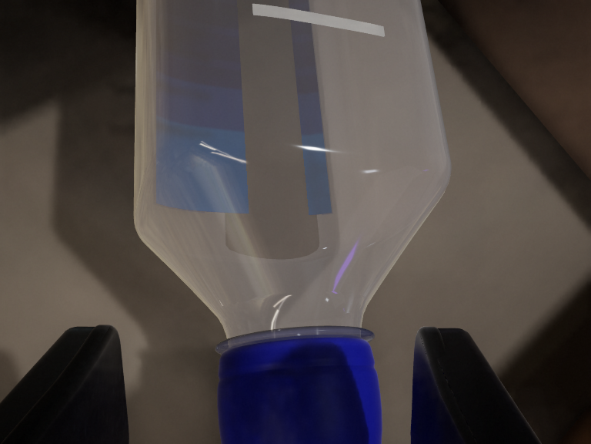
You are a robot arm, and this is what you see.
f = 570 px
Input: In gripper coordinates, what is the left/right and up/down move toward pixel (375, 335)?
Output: 2.6 cm right, 2.0 cm down
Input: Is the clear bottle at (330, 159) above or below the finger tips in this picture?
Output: above
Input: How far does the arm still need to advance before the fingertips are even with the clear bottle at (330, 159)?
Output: 1.7 cm
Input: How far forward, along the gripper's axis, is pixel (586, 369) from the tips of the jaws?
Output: 7.4 cm
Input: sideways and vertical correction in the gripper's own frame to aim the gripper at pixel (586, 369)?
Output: 8.9 cm right, 3.5 cm down
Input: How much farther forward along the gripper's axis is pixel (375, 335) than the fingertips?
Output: 6.3 cm
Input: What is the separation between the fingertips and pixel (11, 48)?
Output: 12.0 cm
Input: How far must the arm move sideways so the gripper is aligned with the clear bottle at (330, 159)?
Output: 1.0 cm right
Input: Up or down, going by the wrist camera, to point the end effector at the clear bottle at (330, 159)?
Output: up
